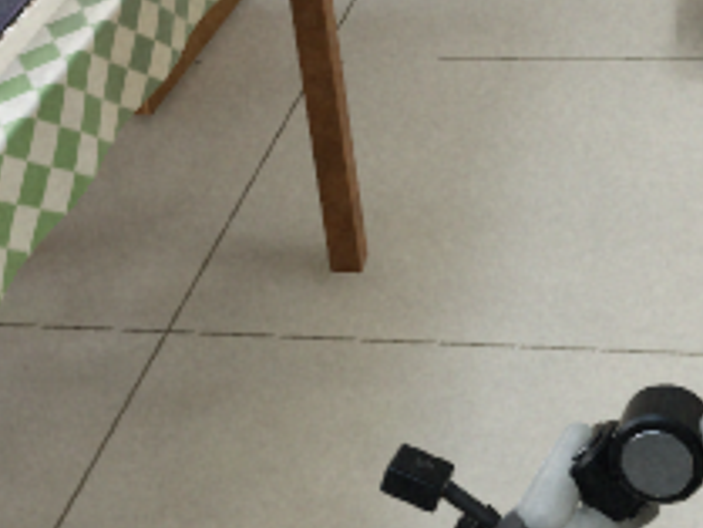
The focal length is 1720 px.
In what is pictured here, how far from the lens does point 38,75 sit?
1.252 meters

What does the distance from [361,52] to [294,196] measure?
48.3 centimetres

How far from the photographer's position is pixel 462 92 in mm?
2736

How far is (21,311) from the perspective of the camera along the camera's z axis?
92.21 inches

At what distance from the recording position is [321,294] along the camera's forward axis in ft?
7.506

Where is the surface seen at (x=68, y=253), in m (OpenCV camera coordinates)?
(-0.405, -0.015, 2.457)

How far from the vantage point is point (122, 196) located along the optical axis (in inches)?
101.61

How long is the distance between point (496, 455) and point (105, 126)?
797 mm

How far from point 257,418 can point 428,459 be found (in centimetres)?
86.5

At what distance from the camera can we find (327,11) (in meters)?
2.128

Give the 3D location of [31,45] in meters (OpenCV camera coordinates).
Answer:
(-0.244, -0.167, 1.301)

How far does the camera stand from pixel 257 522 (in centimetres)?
191.4

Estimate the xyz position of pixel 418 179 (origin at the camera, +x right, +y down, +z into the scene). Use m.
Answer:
(0.098, -0.123, 2.515)

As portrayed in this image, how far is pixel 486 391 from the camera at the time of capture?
2.065 metres

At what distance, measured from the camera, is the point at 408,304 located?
224.3 centimetres
